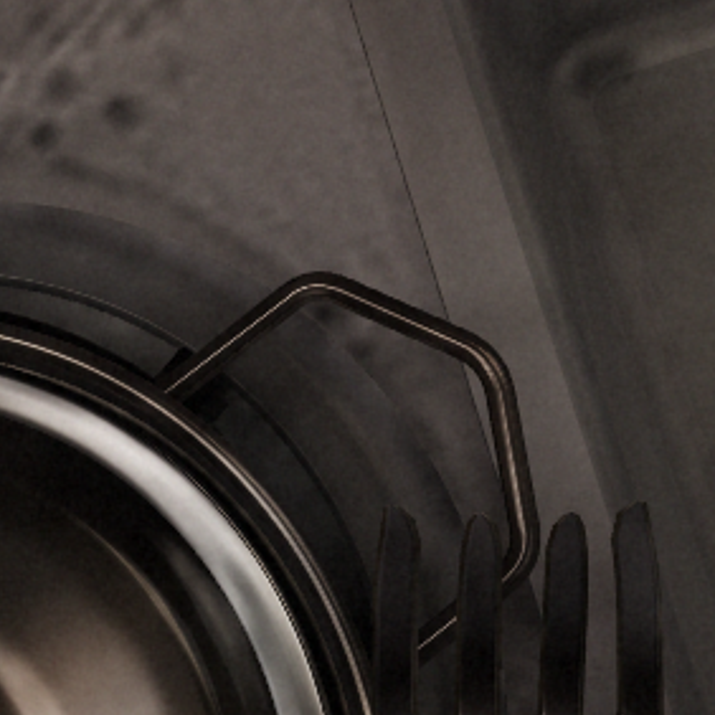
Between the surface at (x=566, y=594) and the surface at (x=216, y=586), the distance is 37 millimeters.
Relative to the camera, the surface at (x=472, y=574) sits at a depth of 141 millimeters.
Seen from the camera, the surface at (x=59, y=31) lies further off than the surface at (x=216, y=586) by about 63 millimeters.
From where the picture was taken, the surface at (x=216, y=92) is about 222 millimeters away.
